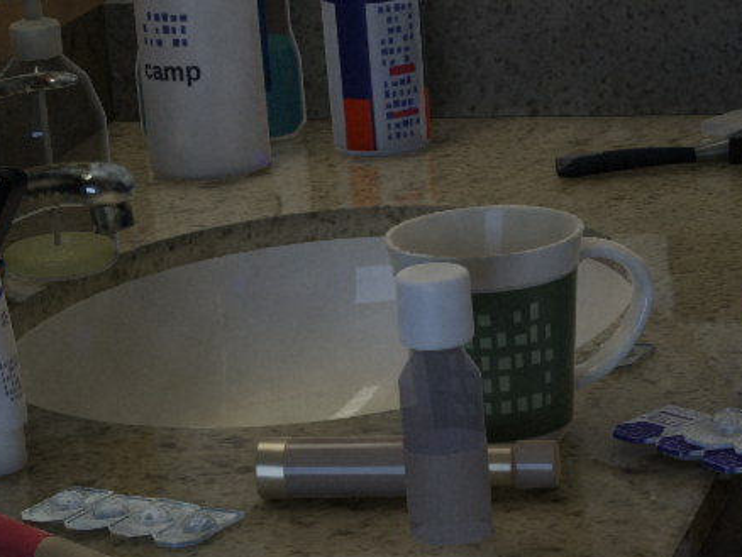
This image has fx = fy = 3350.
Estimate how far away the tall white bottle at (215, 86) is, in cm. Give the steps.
Actual size ≈ 7.7 cm
Opposite edges: (142, 93), (264, 82)
Size in pixels = √((264 - 142)² + (93 - 82)²) = 122 px
Depth = focal length · actual size / size in pixels = 3350 · 7.7 / 122 = 211.4 cm
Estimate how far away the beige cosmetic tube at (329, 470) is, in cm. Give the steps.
Actual size ≈ 2.7 cm
Opposite edges: (329, 437), (330, 497)
Size in pixels = √((330 - 329)² + (497 - 437)²) = 60 px
Depth = focal length · actual size / size in pixels = 3350 · 2.7 / 60 = 150.8 cm
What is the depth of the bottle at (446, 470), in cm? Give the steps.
Actual size ≈ 8.6 cm
Opposite edges: (438, 350), (452, 544)
Size in pixels = √((452 - 438)² + (544 - 350)²) = 195 px
Depth = focal length · actual size / size in pixels = 3350 · 8.6 / 195 = 147.7 cm
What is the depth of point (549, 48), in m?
2.214
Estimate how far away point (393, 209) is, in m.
2.031
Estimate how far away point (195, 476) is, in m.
1.567
